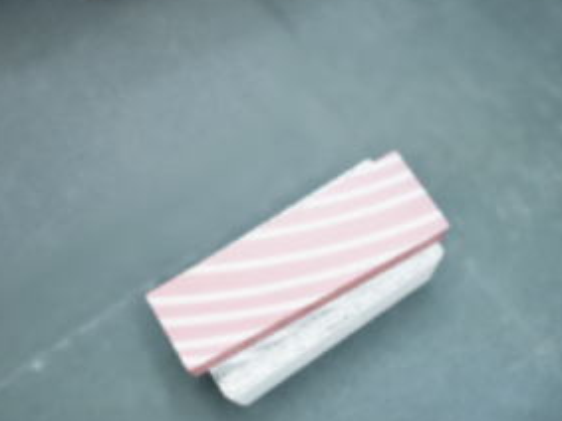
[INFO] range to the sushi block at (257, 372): 144 millimeters
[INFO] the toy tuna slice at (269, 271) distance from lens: 142 millimeters
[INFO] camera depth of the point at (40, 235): 189 millimeters
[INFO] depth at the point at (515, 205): 180 millimeters
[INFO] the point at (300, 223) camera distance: 147 millimeters
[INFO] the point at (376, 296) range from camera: 149 millimeters
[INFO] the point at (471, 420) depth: 155 millimeters
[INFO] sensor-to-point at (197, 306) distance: 140 millimeters
